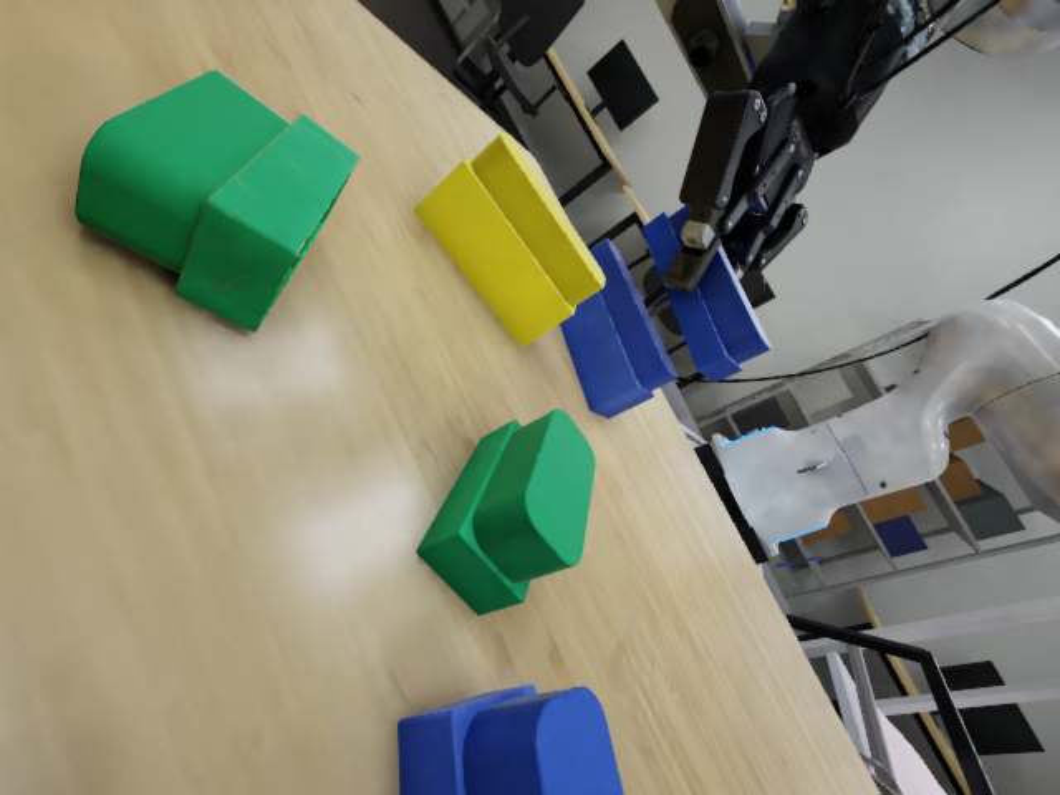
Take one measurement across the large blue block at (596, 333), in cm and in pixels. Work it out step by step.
Actual size ≈ 6.3 cm
Opposite edges: (567, 347), (647, 310)
Size in pixels = √((647 − 567)² + (347 − 310)²) = 88 px
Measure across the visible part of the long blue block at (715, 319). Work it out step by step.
Actual size ≈ 6.4 cm
Opposite edges: (697, 282), (740, 371)
Size in pixels = √((740 − 697)² + (371 − 282)²) = 99 px
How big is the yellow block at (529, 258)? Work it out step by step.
Actual size ≈ 9.4 cm
Opposite edges: (457, 166), (573, 314)
Size in pixels = √((573 − 457)² + (314 − 166)²) = 188 px
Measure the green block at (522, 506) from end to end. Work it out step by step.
Actual size ≈ 7.0 cm
Opposite edges: (445, 581), (589, 443)
Size in pixels = √((589 − 445)² + (581 − 443)²) = 199 px
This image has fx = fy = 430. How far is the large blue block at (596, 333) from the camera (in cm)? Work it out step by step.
Distance = focal length × actual size ÷ size in pixels = 430 × 6.3 ÷ 88 = 30.8 cm
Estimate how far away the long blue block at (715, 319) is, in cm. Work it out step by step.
Distance = focal length × actual size ÷ size in pixels = 430 × 6.4 ÷ 99 = 27.8 cm
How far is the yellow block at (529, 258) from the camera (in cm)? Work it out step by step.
Distance = focal length × actual size ÷ size in pixels = 430 × 9.4 ÷ 188 = 21.5 cm
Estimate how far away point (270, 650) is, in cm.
8.9
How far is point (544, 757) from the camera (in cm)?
8.2
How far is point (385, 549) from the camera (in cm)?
12.1
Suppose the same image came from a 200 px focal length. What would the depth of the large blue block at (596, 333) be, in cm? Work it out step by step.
Distance = focal length × actual size ÷ size in pixels = 200 × 6.3 ÷ 88 = 14.3 cm
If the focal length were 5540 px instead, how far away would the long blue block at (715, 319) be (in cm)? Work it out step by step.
Distance = focal length × actual size ÷ size in pixels = 5540 × 6.4 ÷ 99 = 358.1 cm
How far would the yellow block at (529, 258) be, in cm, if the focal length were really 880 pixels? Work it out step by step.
Distance = focal length × actual size ÷ size in pixels = 880 × 9.4 ÷ 188 = 44.0 cm
